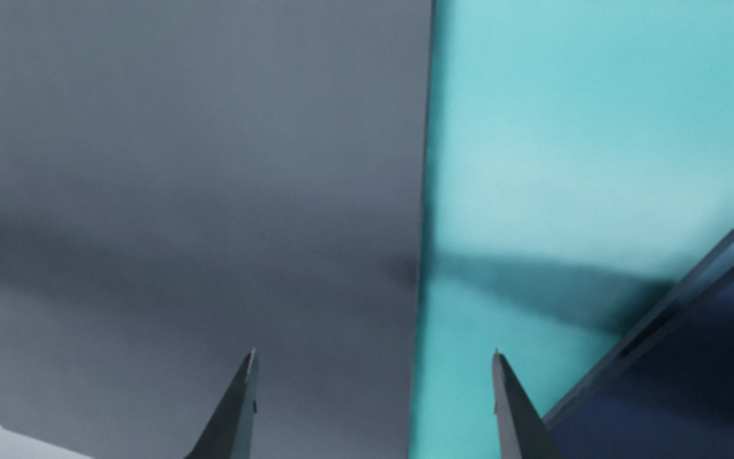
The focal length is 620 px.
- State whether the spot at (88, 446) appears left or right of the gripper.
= left
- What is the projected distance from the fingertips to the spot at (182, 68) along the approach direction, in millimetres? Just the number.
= 47
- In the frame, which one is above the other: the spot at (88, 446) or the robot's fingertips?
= the robot's fingertips
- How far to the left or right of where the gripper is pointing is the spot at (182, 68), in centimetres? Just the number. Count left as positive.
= 4.4
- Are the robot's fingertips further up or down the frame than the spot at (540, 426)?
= up
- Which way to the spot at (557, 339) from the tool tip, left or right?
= right
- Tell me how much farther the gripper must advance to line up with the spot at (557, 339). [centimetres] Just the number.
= 2.1
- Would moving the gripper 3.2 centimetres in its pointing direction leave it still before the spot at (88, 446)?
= yes
